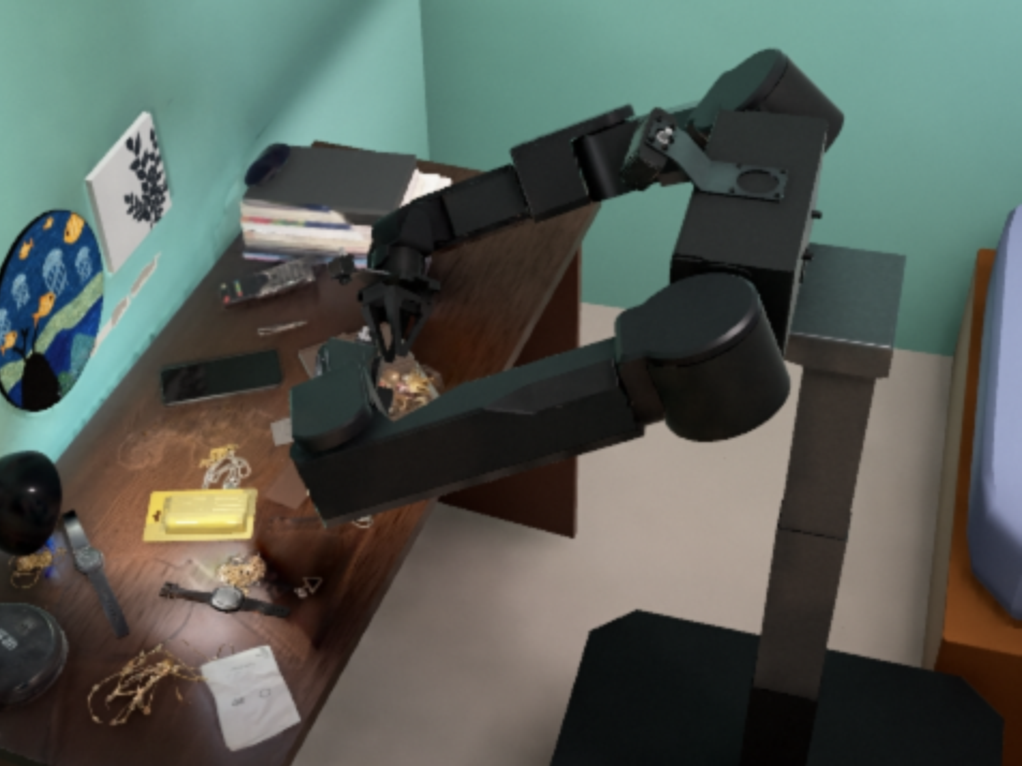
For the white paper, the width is 0.3 ft.
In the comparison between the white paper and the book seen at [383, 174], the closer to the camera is the white paper.
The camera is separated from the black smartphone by 7.0 ft.
